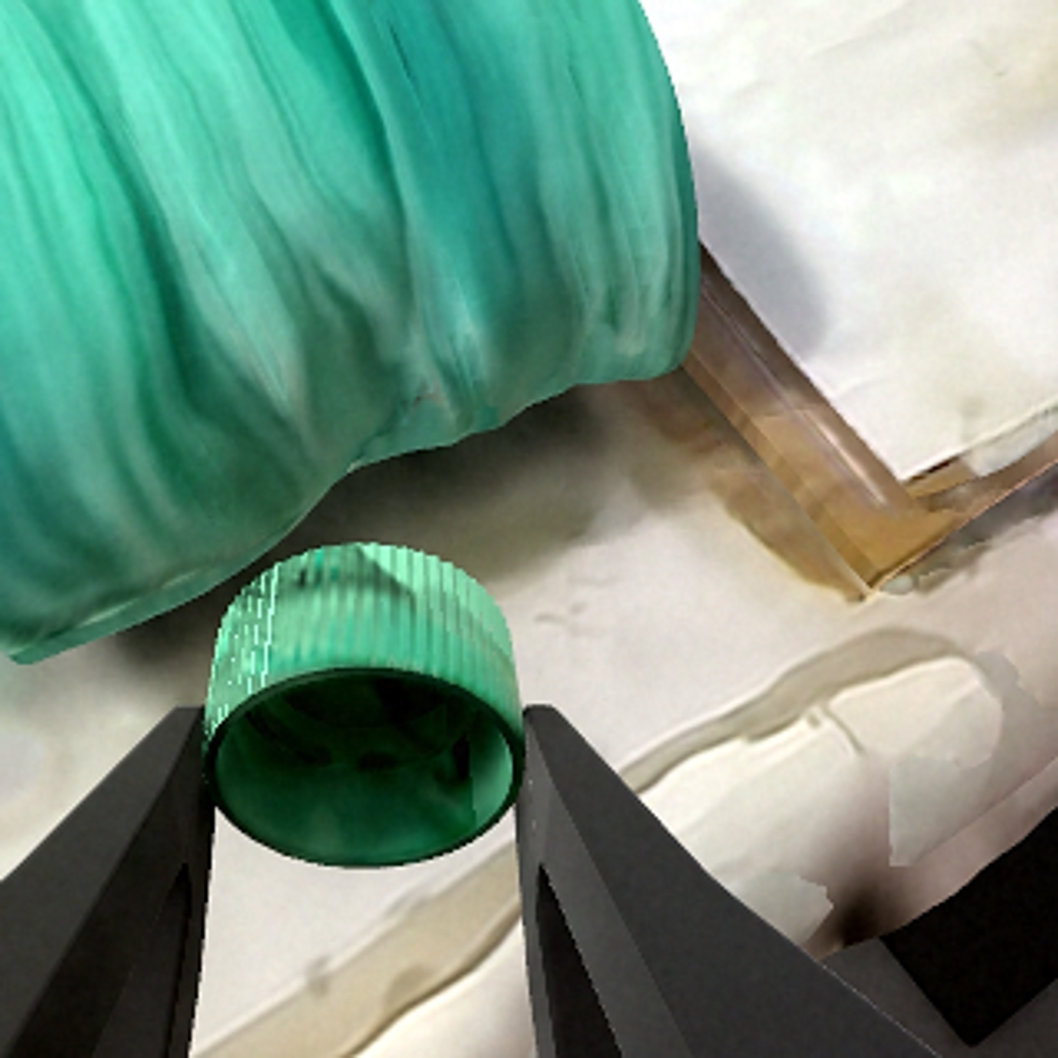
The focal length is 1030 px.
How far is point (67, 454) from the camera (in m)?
0.135
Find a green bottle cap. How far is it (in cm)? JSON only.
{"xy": [342, 689], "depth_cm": 11.4}
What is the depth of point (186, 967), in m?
0.091
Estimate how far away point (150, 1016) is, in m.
0.086
